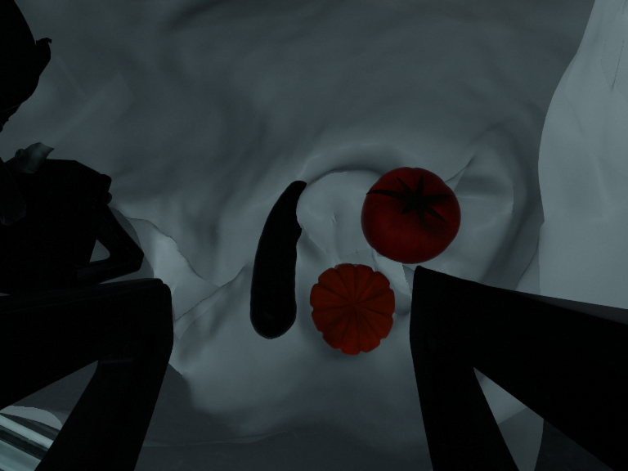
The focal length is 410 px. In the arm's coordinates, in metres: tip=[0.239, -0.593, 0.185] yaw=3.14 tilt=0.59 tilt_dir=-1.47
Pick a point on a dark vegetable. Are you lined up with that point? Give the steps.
Dark vegetable: at (280, 250)
Where the gripper would land: (329, 326)
Error right in the picture ≈ -0.040 m
Error up in the picture ≈ 0.061 m
Picture right, in the arm's axes = (cos(yaw), sin(yaw)) = (cos(3.14), sin(3.14)) = (-1.000, 0.002)
Picture up, in the arm's axes = (-sin(yaw), cos(yaw)) = (-0.002, -1.000)
Move = error right * picture right + error up * picture up = -0.040 * (-1.000, 0.002) + 0.061 * (-0.002, -1.000) = (0.040, -0.061) m
Goal = tip + move = (0.239, -0.593) + (0.040, -0.061) = (0.279, -0.654) m
Distance to move = sqrt(0.040^2 + (-0.061)^2) = 0.073 m
Lined up (within 0.02 m)? 0.073 >= 0.02, so no
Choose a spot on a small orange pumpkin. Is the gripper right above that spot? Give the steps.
Small orange pumpkin: at (365, 320)
Where the gripper would land: (329, 326)
Error right in the picture ≈ 0.027 m
Error up in the picture ≈ 0.005 m
Picture right, in the arm's axes = (cos(yaw), sin(yaw)) = (cos(3.14), sin(3.14)) = (-1.000, 0.002)
Picture up, in the arm's axes = (-sin(yaw), cos(yaw)) = (-0.002, -1.000)
Move = error right * picture right + error up * picture up = 0.027 * (-1.000, 0.002) + 0.005 * (-0.002, -1.000) = (-0.027, -0.005) m
Goal = tip + move = (0.239, -0.593) + (-0.027, -0.005) = (0.212, -0.598) m
Distance to move = sqrt((-0.027)^2 + (-0.005)^2) = 0.027 m
Lined up (within 0.02 m)? 0.027 >= 0.02, so no
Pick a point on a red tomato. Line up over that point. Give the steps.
Red tomato: at (425, 222)
Where the gripper would land: (329, 326)
Error right in the picture ≈ 0.072 m
Error up in the picture ≈ 0.074 m
Picture right, in the arm's axes = (cos(yaw), sin(yaw)) = (cos(3.14), sin(3.14)) = (-1.000, 0.002)
Picture up, in the arm's axes = (-sin(yaw), cos(yaw)) = (-0.002, -1.000)
Move = error right * picture right + error up * picture up = 0.072 * (-1.000, 0.002) + 0.074 * (-0.002, -1.000) = (-0.072, -0.074) m
Goal = tip + move = (0.239, -0.593) + (-0.072, -0.074) = (0.167, -0.667) m
Distance to move = sqrt((-0.072)^2 + (-0.074)^2) = 0.103 m
Lined up before moving (within 0.02 m)? 0.103 >= 0.02, so no
